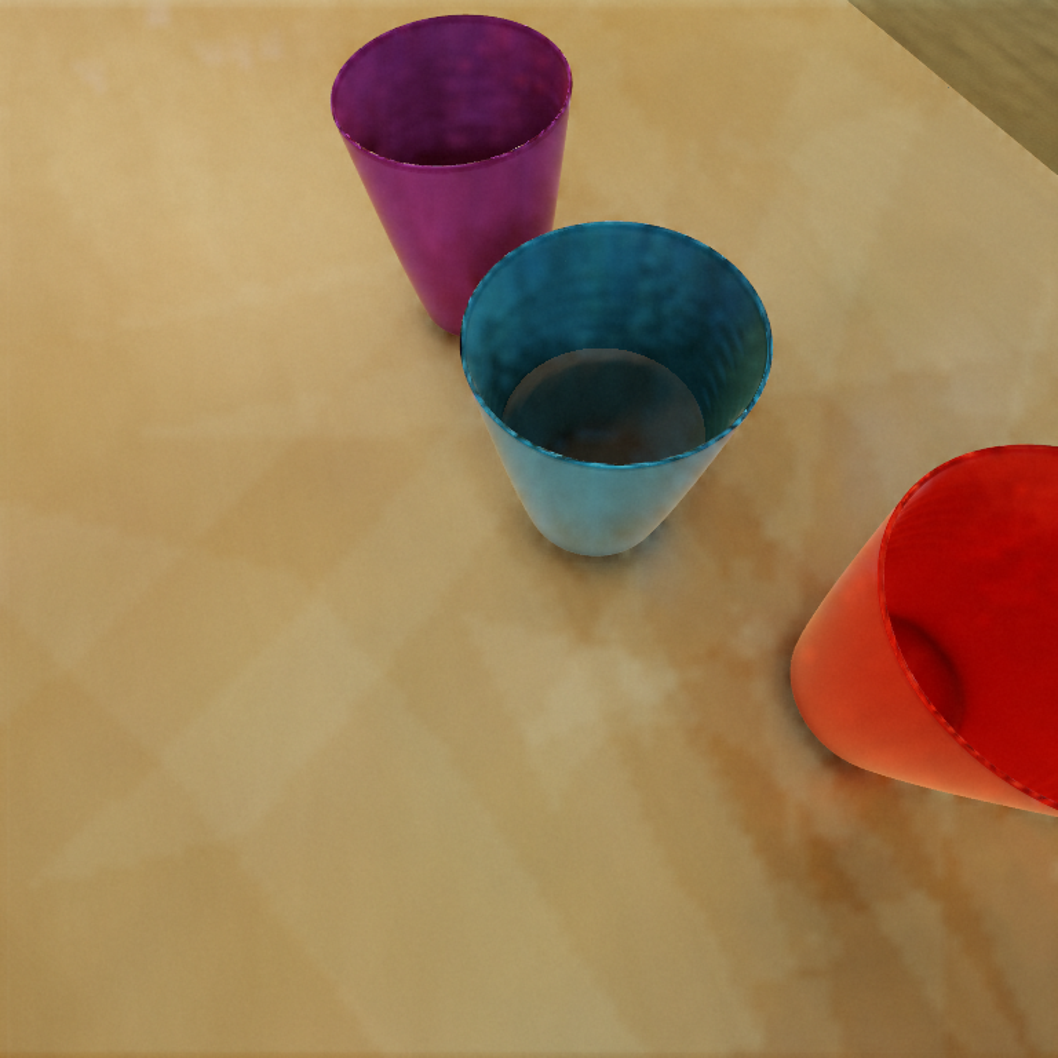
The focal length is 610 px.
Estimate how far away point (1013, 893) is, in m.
0.174
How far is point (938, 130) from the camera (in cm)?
30.2
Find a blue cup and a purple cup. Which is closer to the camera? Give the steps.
Blue cup: pixel (666, 328), depth ~ 18.8 cm
Purple cup: pixel (407, 110), depth ~ 22.5 cm
Depths: 18.8 < 22.5
Answer: blue cup
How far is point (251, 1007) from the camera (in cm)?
17.1
